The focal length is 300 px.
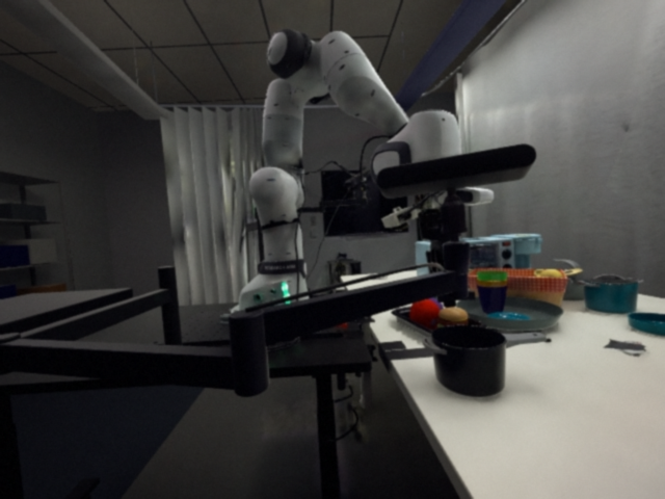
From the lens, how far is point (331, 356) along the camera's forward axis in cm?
60.6

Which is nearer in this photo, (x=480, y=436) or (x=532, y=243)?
(x=480, y=436)

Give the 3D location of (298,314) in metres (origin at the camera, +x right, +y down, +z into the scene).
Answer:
(-0.025, 0.048, 0.221)

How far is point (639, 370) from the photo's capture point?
0.505 meters

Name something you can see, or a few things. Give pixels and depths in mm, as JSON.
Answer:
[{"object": "blue frying pan", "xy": [639, 322], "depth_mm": 664}, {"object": "black pot", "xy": [460, 361], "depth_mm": 454}, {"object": "blue pot", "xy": [603, 294], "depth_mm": 806}]

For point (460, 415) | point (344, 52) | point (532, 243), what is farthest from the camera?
point (532, 243)

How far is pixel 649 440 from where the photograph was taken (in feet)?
1.147

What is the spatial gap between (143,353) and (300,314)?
0.119 metres

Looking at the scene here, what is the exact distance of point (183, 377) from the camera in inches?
8.37

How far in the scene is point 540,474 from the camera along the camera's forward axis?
12.32 inches

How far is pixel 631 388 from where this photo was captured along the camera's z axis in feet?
1.495

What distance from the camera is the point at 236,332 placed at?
0.194 m

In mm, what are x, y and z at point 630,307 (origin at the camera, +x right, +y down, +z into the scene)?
(784, 152, 785)

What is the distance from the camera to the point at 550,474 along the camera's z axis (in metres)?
0.312

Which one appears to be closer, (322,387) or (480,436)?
(480,436)

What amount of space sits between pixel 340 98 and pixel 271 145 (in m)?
0.230

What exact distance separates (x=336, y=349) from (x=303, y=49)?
676mm

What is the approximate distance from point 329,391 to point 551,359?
540mm
